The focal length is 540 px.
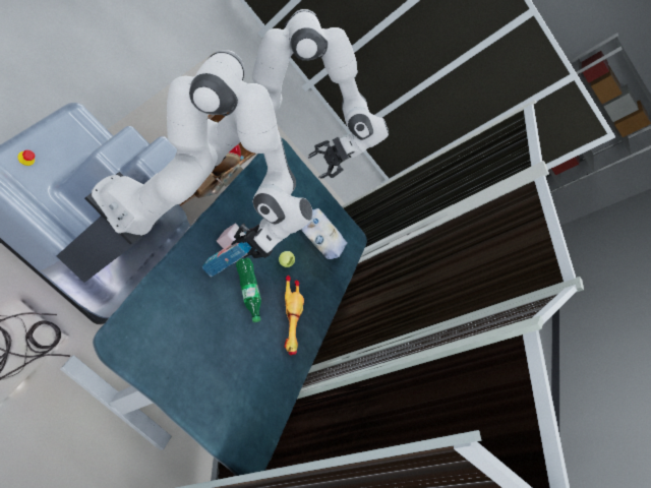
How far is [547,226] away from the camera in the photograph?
6.920ft

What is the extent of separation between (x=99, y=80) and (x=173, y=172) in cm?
170.3

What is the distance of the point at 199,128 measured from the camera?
148.1cm

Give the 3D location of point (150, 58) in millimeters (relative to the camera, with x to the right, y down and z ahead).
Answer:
(-1046, -1107, 3224)

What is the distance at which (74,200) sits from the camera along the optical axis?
82.91 inches

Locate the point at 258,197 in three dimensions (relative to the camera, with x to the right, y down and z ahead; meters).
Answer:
(-0.198, -0.138, 1.608)

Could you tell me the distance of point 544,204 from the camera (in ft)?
7.04

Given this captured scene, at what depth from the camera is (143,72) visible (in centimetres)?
314.5

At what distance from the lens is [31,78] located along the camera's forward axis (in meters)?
2.60

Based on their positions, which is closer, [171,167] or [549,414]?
[549,414]

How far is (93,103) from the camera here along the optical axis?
2806 mm

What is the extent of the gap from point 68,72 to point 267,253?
1802 millimetres

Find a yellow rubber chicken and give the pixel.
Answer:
(293, 315)

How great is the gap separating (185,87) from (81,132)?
1.11m

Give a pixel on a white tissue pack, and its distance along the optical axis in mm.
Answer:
(321, 225), 2431 mm

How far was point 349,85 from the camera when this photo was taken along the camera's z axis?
6.675ft

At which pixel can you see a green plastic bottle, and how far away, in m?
(251,289), 2.012 m

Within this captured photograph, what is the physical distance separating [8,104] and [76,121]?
449 mm

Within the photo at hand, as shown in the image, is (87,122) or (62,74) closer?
(87,122)

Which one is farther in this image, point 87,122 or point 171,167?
point 87,122
